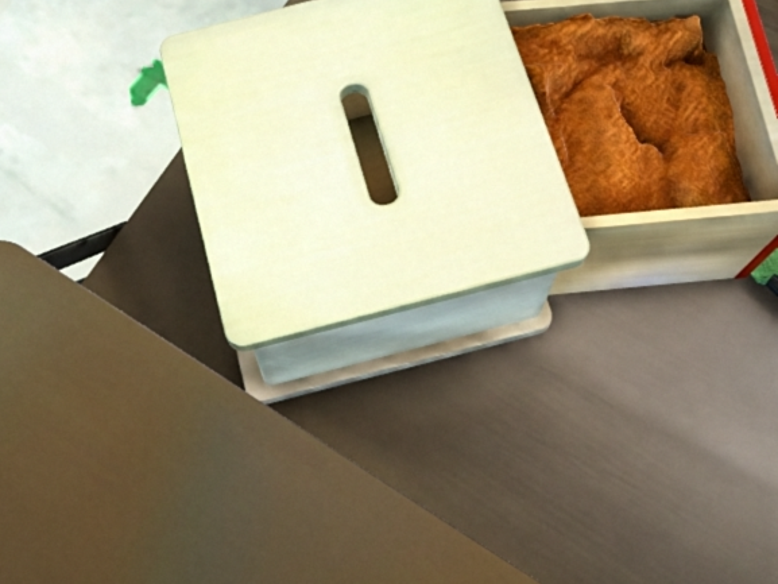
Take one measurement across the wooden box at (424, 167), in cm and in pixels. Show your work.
Real size ~ 15.2 cm
Endpoints: (199, 224), (549, 136)
Size in the image = sqrt((549 - 199)**2 + (224 - 136)**2) = 361 px
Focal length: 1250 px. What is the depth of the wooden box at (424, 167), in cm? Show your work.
Distance from the camera = focal length * real size / size in the image = 1250 * 15.2 / 361 = 52.6 cm
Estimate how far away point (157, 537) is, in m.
0.458
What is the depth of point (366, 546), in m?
0.450
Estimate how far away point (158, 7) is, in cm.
153.0
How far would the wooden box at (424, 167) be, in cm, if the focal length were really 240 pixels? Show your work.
Distance from the camera = focal length * real size / size in the image = 240 * 15.2 / 361 = 10.1 cm
